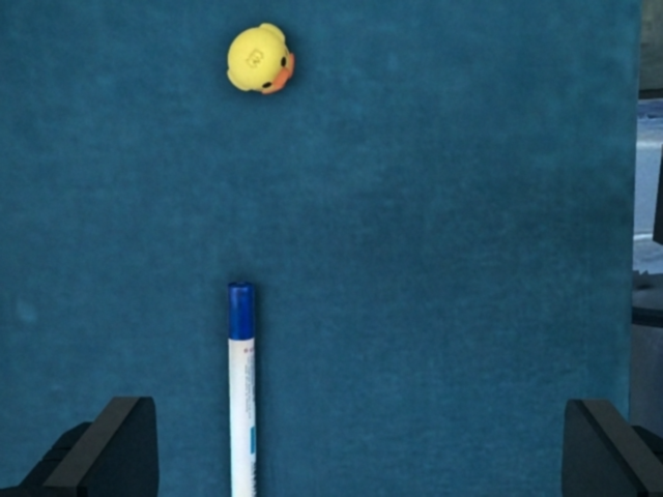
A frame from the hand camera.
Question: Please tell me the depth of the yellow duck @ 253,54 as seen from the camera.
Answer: 37.9 cm

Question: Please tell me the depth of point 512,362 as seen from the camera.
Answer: 43.5 cm

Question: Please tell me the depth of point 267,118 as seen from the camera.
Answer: 41.7 cm

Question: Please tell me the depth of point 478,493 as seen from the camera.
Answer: 45.0 cm

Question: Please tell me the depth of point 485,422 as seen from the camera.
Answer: 44.2 cm

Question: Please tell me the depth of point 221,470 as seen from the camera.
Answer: 45.6 cm

